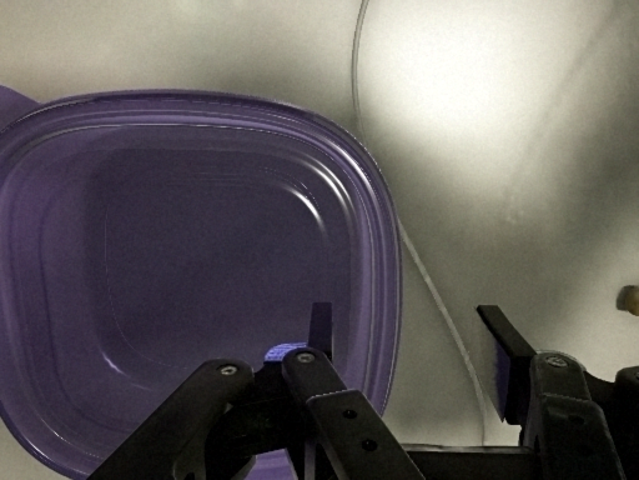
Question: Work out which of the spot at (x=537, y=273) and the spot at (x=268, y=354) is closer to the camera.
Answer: the spot at (x=268, y=354)

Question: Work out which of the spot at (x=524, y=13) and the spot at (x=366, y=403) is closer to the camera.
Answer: the spot at (x=366, y=403)

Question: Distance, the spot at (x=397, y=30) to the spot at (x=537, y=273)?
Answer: 13.7 centimeters

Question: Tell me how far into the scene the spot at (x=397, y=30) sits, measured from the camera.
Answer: 21.1 centimeters

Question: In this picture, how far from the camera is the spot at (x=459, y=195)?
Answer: 23.0 centimeters

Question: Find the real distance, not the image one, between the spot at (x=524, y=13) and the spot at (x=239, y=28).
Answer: 12.7 centimeters

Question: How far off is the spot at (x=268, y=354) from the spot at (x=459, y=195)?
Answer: 13.9 centimeters

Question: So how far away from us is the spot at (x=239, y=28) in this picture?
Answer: 21.1 centimeters

